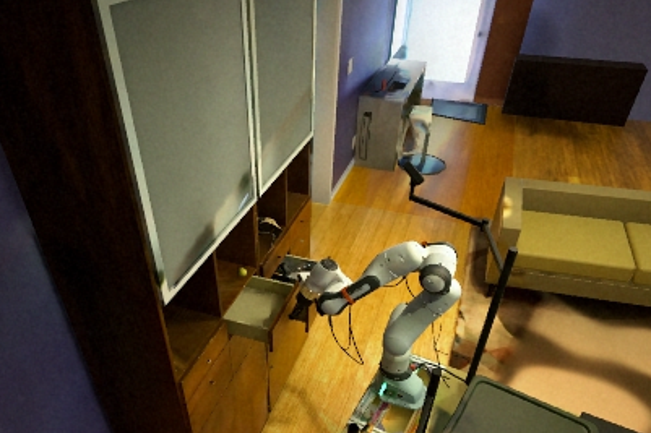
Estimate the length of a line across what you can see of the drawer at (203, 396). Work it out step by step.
True size ≈ 35.8 cm
Opposite edges: (186, 425), (230, 352)
Size in pixels = √((230 - 186)² + (425 - 352)²) = 85 px
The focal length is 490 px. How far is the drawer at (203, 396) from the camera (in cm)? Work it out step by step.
Distance from the camera = focal length · true size / size in pixels = 490 · 35.8 / 85 = 206.4 cm
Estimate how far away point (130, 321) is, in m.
1.583
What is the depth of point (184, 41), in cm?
130.2
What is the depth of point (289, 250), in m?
2.590
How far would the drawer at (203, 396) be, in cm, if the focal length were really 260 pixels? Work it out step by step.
Distance from the camera = focal length · true size / size in pixels = 260 · 35.8 / 85 = 109.5 cm
